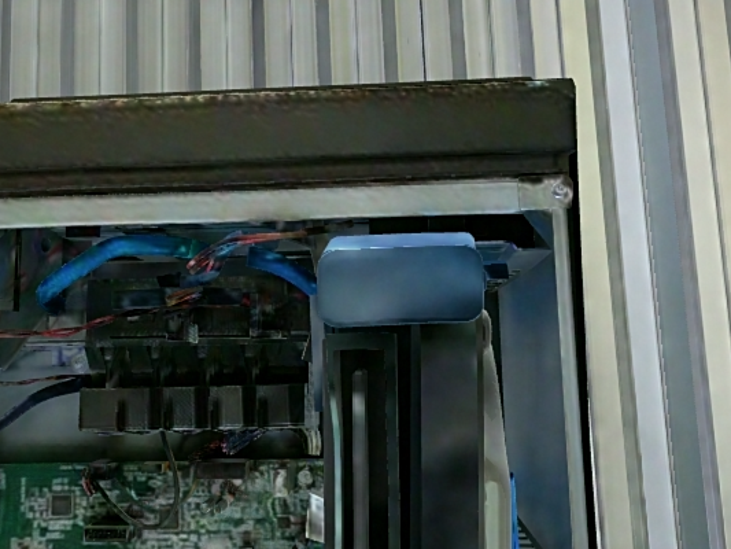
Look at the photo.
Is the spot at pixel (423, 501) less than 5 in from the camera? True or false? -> True
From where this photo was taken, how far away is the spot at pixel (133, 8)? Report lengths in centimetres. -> 43.0 cm
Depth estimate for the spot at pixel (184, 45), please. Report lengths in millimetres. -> 413 mm
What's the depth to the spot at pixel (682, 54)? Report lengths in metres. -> 0.397 m
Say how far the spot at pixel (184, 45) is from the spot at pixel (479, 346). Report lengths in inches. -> 15.4 in
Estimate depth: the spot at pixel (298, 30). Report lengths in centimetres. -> 41.1 cm
